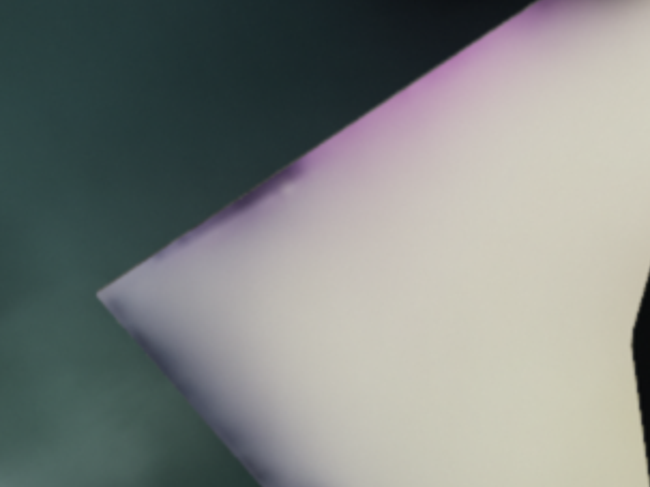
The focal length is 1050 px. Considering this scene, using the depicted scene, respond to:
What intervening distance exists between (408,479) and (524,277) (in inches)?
1.76

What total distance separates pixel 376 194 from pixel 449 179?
0.041ft

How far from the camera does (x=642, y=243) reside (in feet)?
0.598

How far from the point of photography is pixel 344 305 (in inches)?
7.22

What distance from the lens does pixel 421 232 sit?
17.9cm

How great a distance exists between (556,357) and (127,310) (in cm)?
7.7

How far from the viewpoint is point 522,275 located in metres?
0.183

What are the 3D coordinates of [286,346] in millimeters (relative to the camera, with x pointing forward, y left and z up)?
(185, 7, -18)

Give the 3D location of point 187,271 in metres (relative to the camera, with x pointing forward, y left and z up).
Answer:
(0.179, 0.023, -0.005)

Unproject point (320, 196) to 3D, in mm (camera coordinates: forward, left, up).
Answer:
(176, 1, 8)

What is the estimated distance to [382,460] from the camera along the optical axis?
0.195m

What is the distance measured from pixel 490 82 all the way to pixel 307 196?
35 millimetres

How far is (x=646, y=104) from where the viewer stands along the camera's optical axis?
0.569 ft

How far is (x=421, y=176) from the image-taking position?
0.176m

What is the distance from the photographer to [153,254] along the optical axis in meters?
0.179

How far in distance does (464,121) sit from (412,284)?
0.099ft

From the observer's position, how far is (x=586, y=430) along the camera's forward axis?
7.68 inches
